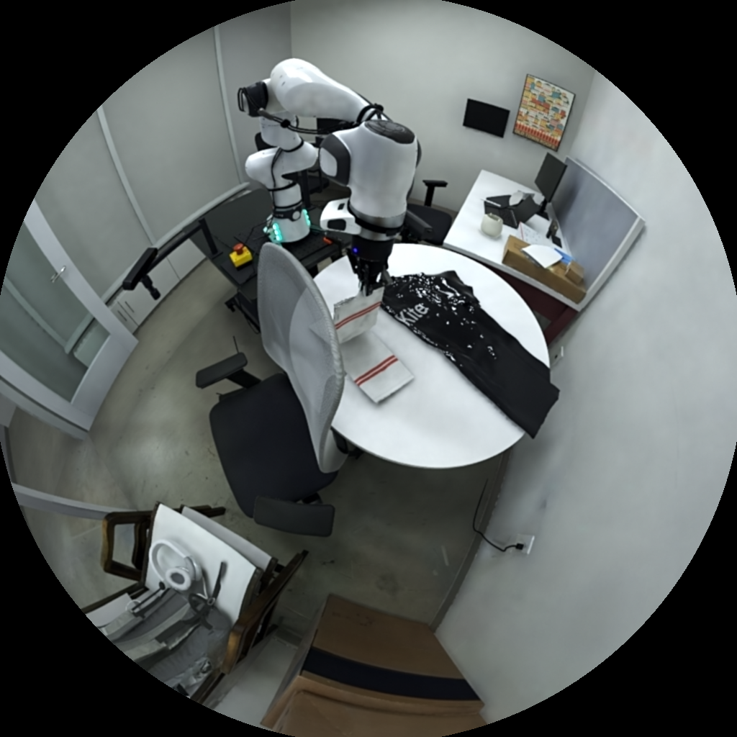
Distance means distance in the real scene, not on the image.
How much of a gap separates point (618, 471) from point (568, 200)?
1.92 metres

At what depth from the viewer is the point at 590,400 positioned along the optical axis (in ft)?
2.35

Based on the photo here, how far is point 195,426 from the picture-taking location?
1.34 metres

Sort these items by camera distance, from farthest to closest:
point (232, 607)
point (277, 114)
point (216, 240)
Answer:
point (216, 240) → point (232, 607) → point (277, 114)

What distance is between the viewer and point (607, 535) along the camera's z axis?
36.1 centimetres

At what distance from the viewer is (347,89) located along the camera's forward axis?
0.934 feet

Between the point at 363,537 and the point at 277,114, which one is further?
the point at 363,537

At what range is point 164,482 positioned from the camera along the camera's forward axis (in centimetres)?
114.0

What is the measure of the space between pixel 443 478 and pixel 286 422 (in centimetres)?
87.8

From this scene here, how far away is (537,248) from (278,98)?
1207 mm

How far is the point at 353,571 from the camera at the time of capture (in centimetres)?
101.1

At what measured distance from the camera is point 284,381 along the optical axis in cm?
99.0

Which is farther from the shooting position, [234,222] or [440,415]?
[234,222]

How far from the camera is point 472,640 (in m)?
0.53

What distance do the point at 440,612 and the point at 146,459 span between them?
6.449 feet

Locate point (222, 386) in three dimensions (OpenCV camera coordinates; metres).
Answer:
(-0.936, 0.118, 1.480)

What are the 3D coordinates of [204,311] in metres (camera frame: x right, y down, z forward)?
(-1.343, -0.469, 1.795)
